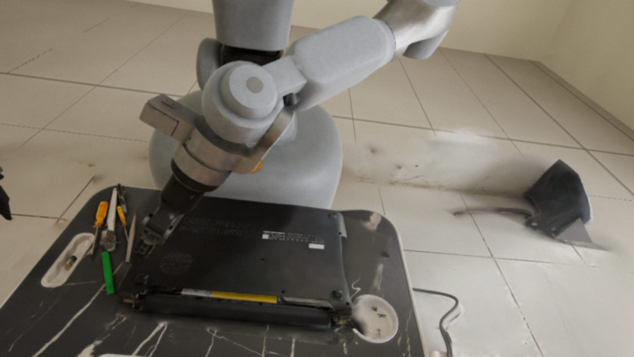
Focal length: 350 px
For this image, is the yellow screwdriver near (101, 207) less than 45 cm away from the camera?
No

What's the z-distance of the dark grey angular fragment near (562, 222) from the camera, in centimeters?
118.2

how far away is the dark grey angular fragment near (562, 222) from the white cleaning brush near (108, 245)
Report lengths in centimeters.
131.1

100 cm: is the white cleaning brush near (108, 245) farther than that from the camera?
No

Checking: how far is the green plastic spudger near (109, 275) from my camera right now, in centimeters?
57.5

Please estimate how far the black laptop near (292, 250) lies from the green plastic spudger near (109, 275). Report lengths in centimeters.
29.9

